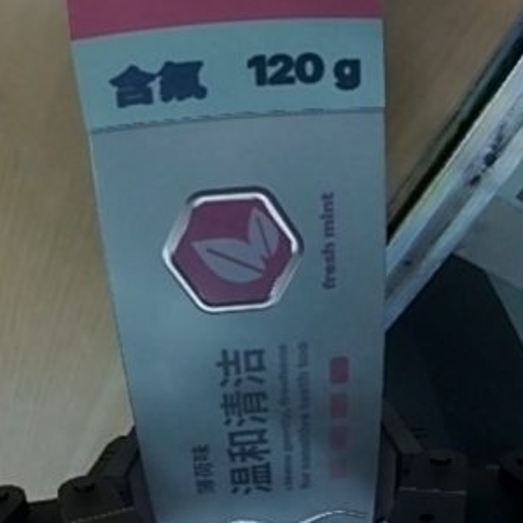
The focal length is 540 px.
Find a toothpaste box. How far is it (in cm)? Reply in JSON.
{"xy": [216, 13], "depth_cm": 8.6}
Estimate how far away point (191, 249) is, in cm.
10.4
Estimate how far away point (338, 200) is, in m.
0.102
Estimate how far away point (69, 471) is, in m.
0.278
